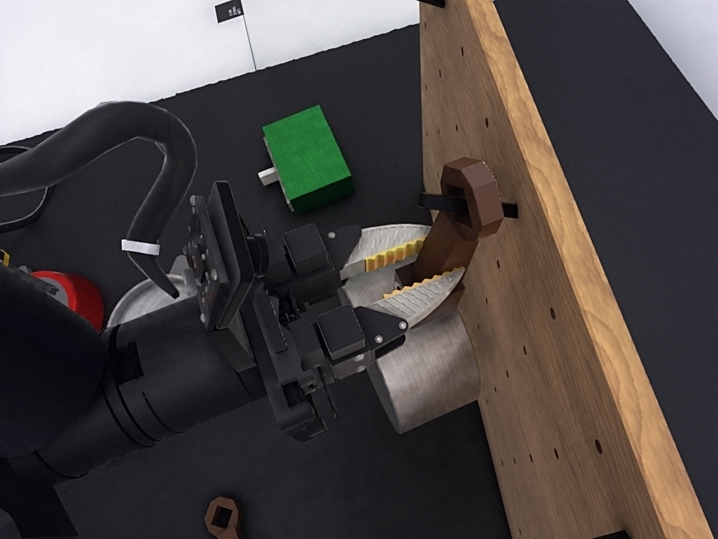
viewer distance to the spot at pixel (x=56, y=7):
34.2 inches
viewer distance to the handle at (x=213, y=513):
17.4 inches
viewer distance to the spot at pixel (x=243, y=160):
24.7 inches
